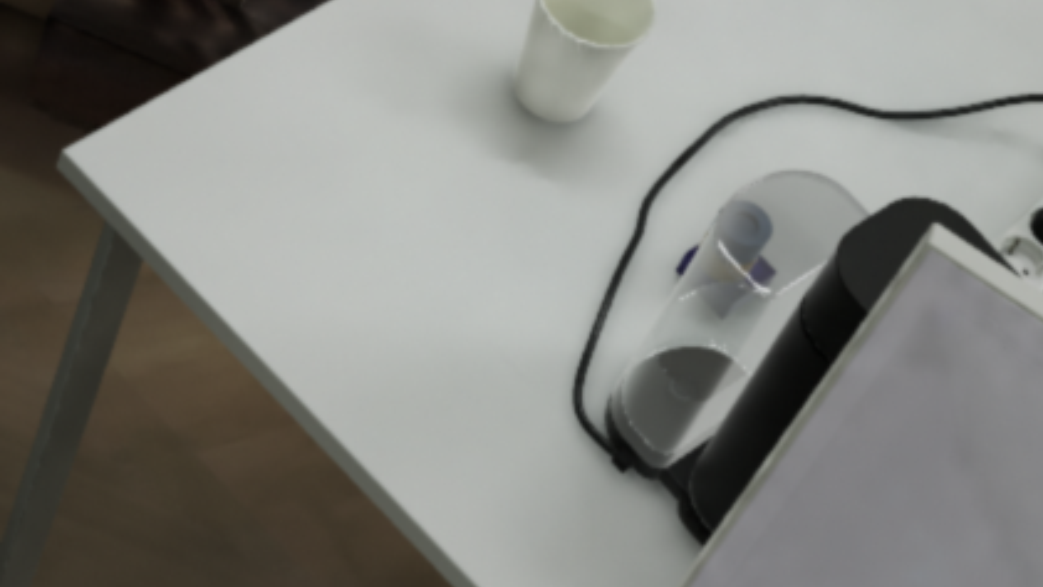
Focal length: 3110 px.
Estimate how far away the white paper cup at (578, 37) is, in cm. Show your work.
Physical size ≈ 7.6 cm
Edge pixels: (535, 2), (618, 69)
Size in the image = √((618 − 535)² + (69 − 2)²) = 107 px
Depth = focal length × physical size / size in the image = 3110 × 7.6 / 107 = 220.9 cm
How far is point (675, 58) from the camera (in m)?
2.33
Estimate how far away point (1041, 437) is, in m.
1.65
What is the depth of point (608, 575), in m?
2.05
